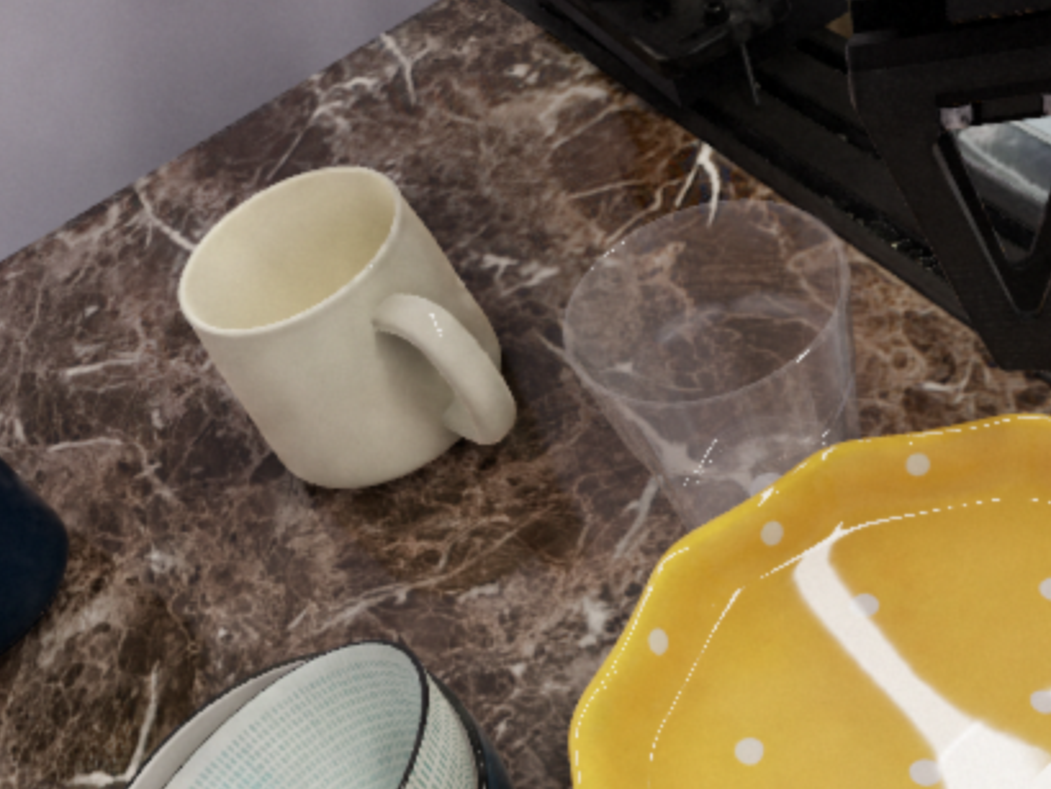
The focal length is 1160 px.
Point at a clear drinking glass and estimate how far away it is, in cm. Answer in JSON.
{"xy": [700, 330], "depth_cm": 38.3}
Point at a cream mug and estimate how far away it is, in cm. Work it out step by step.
Pixel: (312, 291)
Endpoints: (253, 195), (431, 462)
Size in the image = √((431 - 253)² + (462 - 195)²) = 321 px
Actual size ≈ 12.6 cm
Depth = focal length · actual size / size in the image = 1160 · 12.6 / 321 = 45.5 cm
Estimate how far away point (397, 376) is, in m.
0.423
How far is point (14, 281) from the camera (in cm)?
64.1
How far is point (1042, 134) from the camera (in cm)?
46.8
